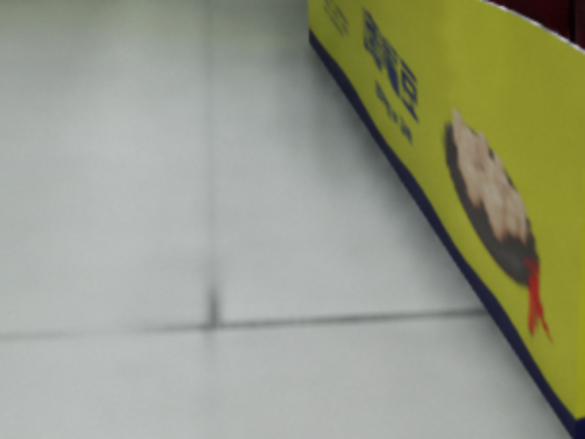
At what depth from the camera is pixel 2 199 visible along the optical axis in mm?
1048

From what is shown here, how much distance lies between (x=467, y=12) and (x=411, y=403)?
0.135m

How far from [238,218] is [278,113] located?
0.274ft

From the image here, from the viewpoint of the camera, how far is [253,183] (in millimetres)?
1050

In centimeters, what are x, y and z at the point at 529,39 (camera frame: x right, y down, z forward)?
(7.7, -5.8, 87.0)

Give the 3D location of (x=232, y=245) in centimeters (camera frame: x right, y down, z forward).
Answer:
(-2.3, 1.0, 101.1)

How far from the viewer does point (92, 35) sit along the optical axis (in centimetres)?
116.5

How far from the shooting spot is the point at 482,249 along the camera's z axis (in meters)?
0.951

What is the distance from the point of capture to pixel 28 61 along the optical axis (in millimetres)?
1147

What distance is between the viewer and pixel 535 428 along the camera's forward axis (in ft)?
2.961

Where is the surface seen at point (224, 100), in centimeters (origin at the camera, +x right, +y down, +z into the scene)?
(-2.8, -4.9, 111.0)

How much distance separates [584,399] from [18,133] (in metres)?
0.311

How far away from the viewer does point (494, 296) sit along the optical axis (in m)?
0.947

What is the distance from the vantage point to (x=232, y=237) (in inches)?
39.99

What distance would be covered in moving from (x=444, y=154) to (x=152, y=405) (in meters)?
0.145

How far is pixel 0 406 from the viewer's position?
0.926 metres
